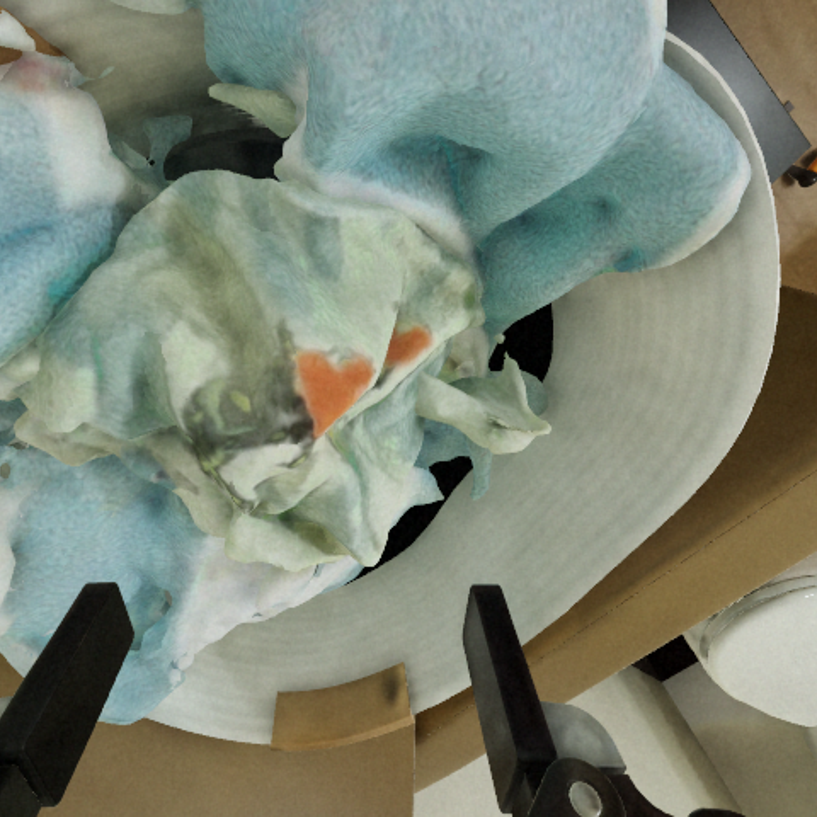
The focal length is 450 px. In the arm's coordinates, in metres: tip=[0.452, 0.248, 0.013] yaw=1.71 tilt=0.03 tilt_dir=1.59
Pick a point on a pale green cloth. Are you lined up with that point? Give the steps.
Pale green cloth: at (181, 356)
Going straight down, the gripper lands at: (308, 479)
Offset right in the image ≈ -0.042 m
Offset up in the image ≈ 0.040 m
Image right, in the arm's axes = (cos(yaw), sin(yaw)) = (cos(1.71), sin(1.71)) = (-0.139, 0.990)
Image up, in the arm's axes = (-sin(yaw), cos(yaw)) = (-0.990, -0.139)
Move = offset right × image right + offset up × image up = -0.042 × (-0.139, 0.990) + 0.040 × (-0.990, -0.139) = (-0.034, -0.047) m
New position = tip + move = (0.452, 0.248) + (-0.034, -0.047) = (0.418, 0.201) m
Distance to move = √((-0.034)² + (-0.047)²) = 0.058 m
Lined up (within 0.02 m)? 0.058 ≥ 0.02, so no
